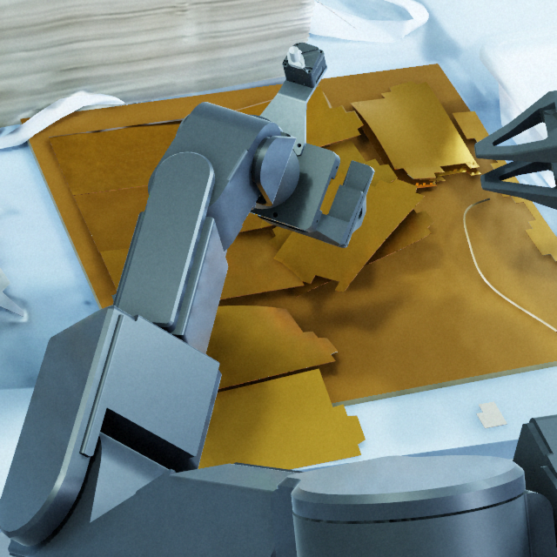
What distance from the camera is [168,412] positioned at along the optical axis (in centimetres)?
138.8

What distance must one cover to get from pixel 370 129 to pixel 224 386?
38.6 cm

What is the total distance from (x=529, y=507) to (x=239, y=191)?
522 millimetres

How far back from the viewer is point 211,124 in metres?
1.525

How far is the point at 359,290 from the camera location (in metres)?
1.758

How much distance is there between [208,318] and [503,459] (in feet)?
1.438

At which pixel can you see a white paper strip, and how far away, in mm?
(26,130), 1864 mm

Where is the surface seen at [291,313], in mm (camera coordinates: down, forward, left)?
(29, 1727, -11)

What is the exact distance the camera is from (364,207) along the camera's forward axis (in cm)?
168.0

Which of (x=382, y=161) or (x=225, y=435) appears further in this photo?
(x=382, y=161)

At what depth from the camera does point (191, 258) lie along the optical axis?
1.449 m

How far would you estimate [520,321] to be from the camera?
1.751 metres

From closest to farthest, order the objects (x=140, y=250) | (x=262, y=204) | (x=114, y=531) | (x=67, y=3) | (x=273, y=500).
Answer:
(x=273, y=500)
(x=114, y=531)
(x=140, y=250)
(x=262, y=204)
(x=67, y=3)

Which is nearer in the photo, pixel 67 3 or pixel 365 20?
pixel 67 3

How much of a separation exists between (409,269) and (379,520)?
2.589 ft

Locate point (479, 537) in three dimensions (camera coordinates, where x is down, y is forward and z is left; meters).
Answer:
(0.127, 1.015, -0.099)

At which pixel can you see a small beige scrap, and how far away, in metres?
(490,410), 1.674 metres

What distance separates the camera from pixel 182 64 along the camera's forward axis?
6.303 ft

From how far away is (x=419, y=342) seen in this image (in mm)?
1717
